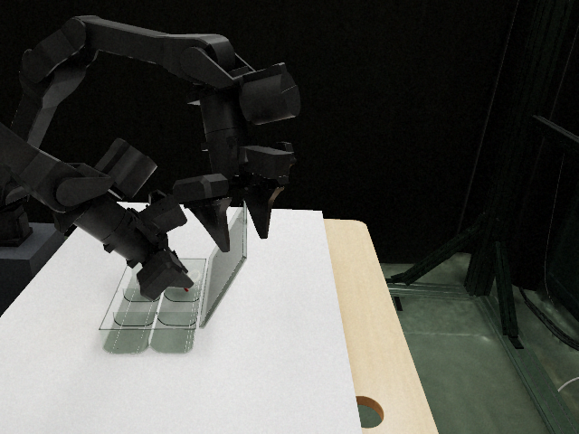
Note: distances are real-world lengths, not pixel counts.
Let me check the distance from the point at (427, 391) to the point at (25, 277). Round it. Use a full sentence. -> Measured in 3D, the distance from the point at (427, 391) to the point at (25, 277) is 1.2 metres.
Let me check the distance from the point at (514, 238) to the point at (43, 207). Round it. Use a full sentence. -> Measured in 3D, the distance from the point at (514, 238) to the point at (43, 207) is 2.1 metres.
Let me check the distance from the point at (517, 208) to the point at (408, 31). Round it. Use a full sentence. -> Measured in 3D, the distance from the point at (517, 208) to the point at (408, 31) is 0.9 metres.
